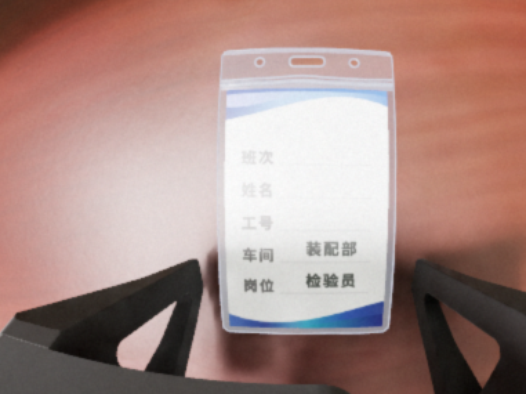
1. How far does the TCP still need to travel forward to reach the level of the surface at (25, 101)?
1.4 inches
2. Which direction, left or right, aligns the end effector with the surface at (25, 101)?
Left
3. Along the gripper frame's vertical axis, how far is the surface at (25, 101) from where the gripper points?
3.0 inches up
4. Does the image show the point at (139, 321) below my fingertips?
Yes
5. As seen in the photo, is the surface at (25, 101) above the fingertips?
Yes
